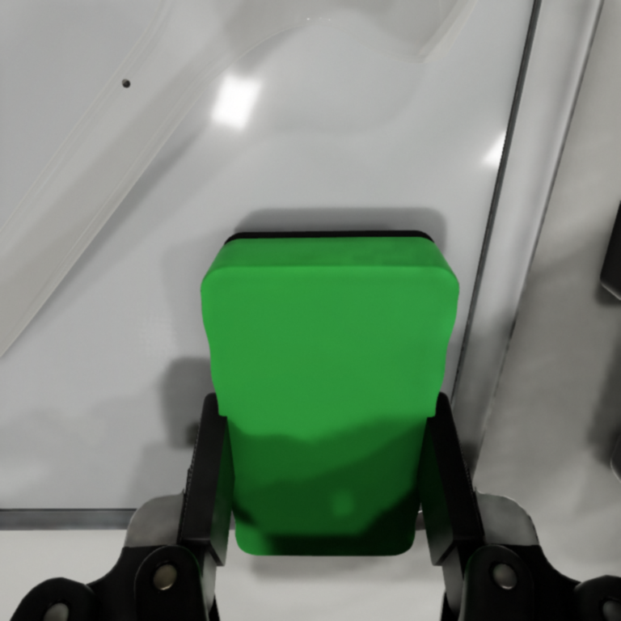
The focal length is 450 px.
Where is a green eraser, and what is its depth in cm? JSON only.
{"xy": [281, 325], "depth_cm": 9.8}
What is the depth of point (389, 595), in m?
0.236
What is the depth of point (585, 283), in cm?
14.1
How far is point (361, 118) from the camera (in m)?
0.106
